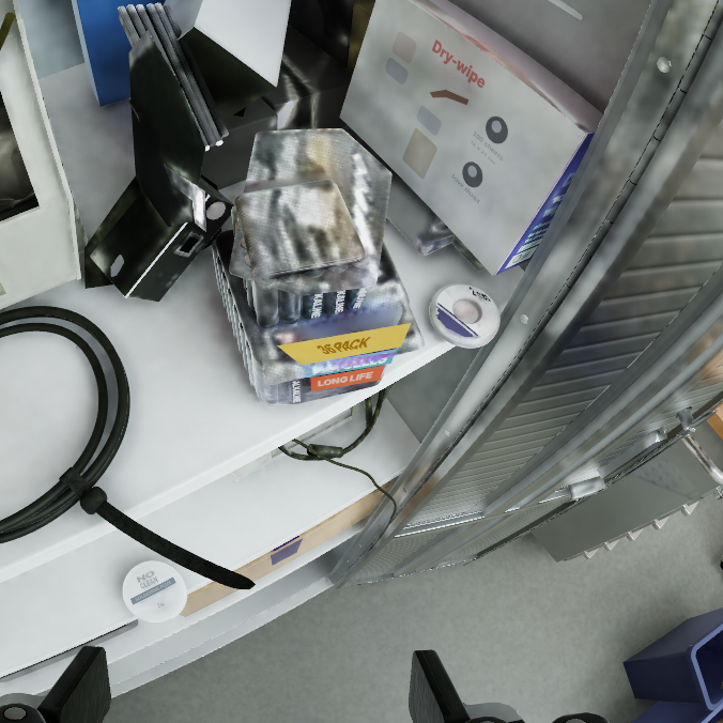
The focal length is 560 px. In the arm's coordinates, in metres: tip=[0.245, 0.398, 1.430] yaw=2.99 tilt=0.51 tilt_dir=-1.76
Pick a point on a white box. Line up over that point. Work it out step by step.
White box: at (492, 162)
Going straight down, the gripper lands at: (272, 647)
Gap right in the picture ≈ 0.114 m
Gap up in the picture ≈ 0.220 m
Picture right, in the arm's axes = (cos(yaw), sin(yaw)) = (cos(2.99), sin(2.99)) = (-0.989, 0.151)
Picture up, in the arm's axes = (-sin(yaw), cos(yaw)) = (-0.151, -0.989)
Move = gap right * picture right + gap up * picture up = 0.114 * (-0.989, 0.151) + 0.220 * (-0.151, -0.989) = (-0.146, -0.200) m
Goal = tip + move = (0.245, 0.398) + (-0.146, -0.200) = (0.099, 0.198) m
Distance to move = sqrt((-0.146)^2 + (-0.200)^2) = 0.248 m
Lined up before the move (within 0.02 m)? 0.248 >= 0.02, so no
